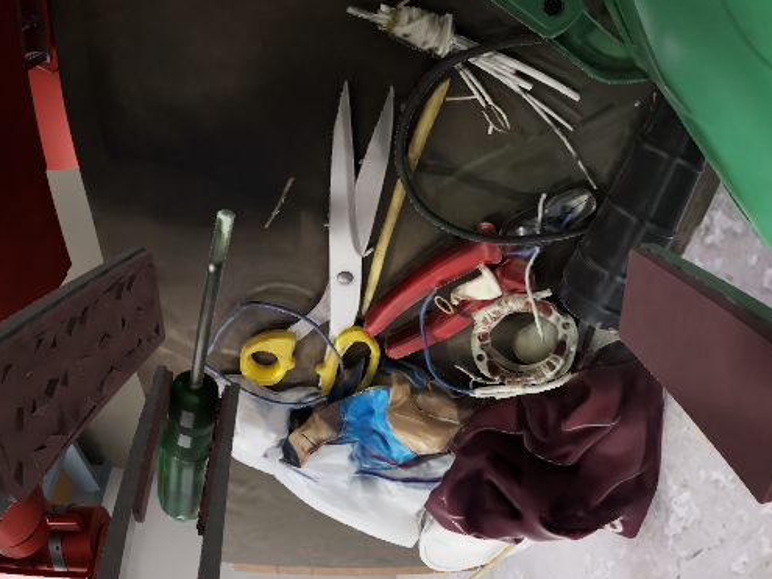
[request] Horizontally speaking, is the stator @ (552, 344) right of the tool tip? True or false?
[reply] true
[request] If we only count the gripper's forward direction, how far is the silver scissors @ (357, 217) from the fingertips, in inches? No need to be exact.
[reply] around 10 in
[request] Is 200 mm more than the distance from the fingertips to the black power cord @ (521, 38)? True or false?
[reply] false
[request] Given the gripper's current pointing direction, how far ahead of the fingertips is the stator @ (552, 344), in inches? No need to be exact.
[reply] around 10 in
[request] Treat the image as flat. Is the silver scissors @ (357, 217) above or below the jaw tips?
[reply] above
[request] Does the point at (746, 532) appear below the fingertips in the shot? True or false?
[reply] true
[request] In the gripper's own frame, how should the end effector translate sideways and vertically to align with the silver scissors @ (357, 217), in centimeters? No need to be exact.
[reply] left by 2 cm, then down by 3 cm
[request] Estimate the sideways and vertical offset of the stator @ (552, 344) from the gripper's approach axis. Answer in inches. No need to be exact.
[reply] right by 5 in, then down by 5 in
